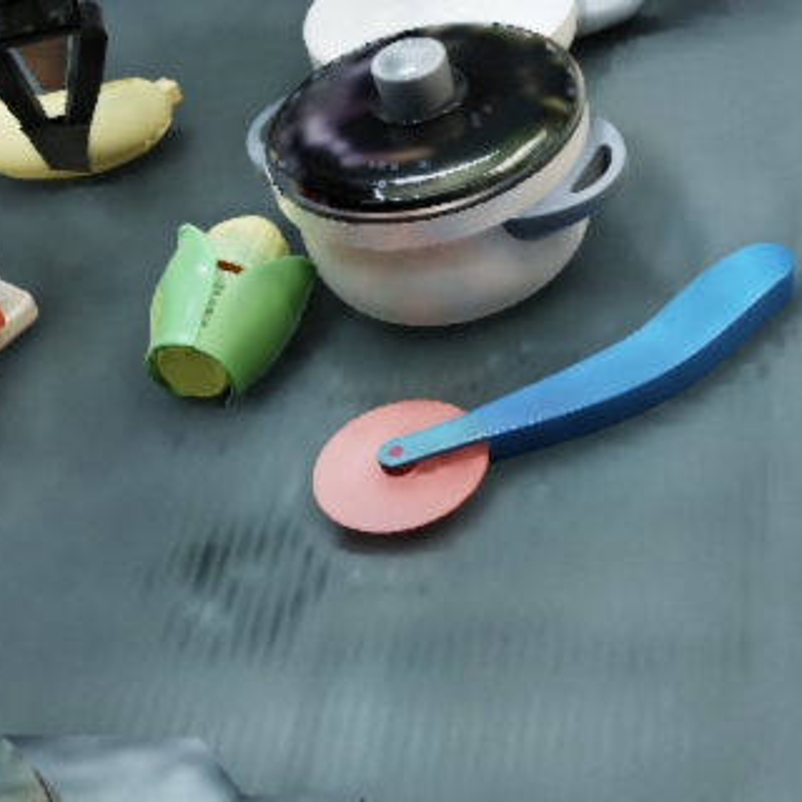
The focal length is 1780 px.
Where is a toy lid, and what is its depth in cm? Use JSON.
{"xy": [469, 83], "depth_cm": 62.6}
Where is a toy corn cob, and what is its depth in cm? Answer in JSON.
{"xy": [226, 314], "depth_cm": 62.1}
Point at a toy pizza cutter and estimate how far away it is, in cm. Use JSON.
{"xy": [432, 457], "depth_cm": 58.3}
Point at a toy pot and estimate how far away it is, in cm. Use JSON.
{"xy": [377, 261], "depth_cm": 61.4}
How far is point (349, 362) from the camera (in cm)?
63.8
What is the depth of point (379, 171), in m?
0.600
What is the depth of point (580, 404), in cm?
57.9
